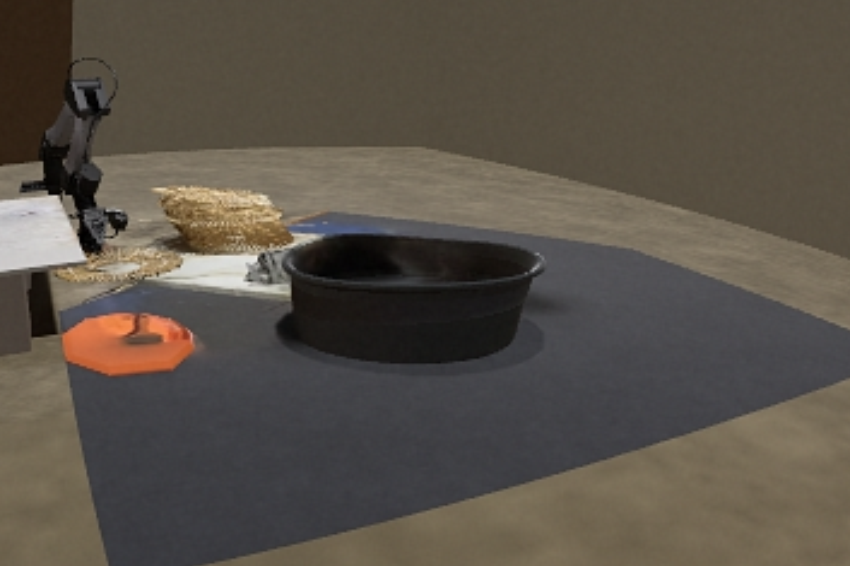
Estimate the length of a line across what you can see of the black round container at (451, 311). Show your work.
Actual size ≈ 40.6 cm
Opposite edges: (291, 298), (524, 298)
Size in pixels = 524 - 291 = 233 px
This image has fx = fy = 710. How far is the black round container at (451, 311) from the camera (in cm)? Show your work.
Depth = focal length × actual size / size in pixels = 710 × 40.6 / 233 = 123.7 cm
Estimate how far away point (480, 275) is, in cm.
147.0
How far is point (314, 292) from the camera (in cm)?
117.3
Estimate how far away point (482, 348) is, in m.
1.220
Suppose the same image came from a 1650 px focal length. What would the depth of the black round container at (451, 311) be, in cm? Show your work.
Depth = focal length × actual size / size in pixels = 1650 × 40.6 / 233 = 287.5 cm
